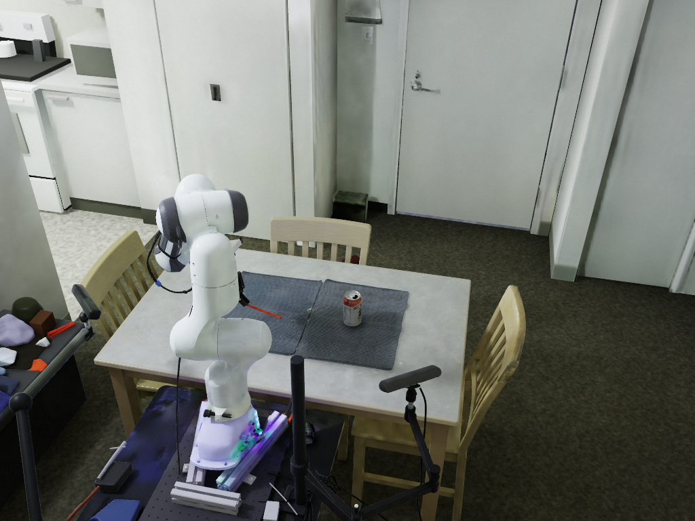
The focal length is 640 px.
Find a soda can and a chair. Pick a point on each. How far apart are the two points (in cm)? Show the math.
Soda can: pixel (351, 311), depth ≈ 223.4 cm
Chair: pixel (352, 229), depth ≈ 264.1 cm
Gap across the image ≈ 30.7 cm
Depth gap = 264.1 - 223.4 = 40.7 cm
Straight-line distance = sqrt(gap across the image^2 + depth gap^2) = sqrt(30.7^2 + 40.7^2) = 51.0 cm
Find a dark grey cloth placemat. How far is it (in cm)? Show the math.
Pixel: (368, 336)
Edges: (309, 317), (400, 331)
Span in the image = sqrt((400 - 309)^2 + (331 - 317)^2) = 92 px
Real span ≈ 33.1 cm
Depth = focal length * real span / span in the image = 640 * 33.1 / 92 = 230.3 cm
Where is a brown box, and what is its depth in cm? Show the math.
Pixel: (45, 325)
Edges: (34, 332), (52, 313)
Span in the image = sqrt((52 - 34)^2 + (332 - 313)^2) = 26 px
Real span ≈ 10.4 cm
Depth = focal length * real span / span in the image = 640 * 10.4 / 26 = 256.0 cm
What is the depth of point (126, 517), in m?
1.642
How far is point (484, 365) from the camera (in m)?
2.317
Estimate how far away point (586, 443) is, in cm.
281.7
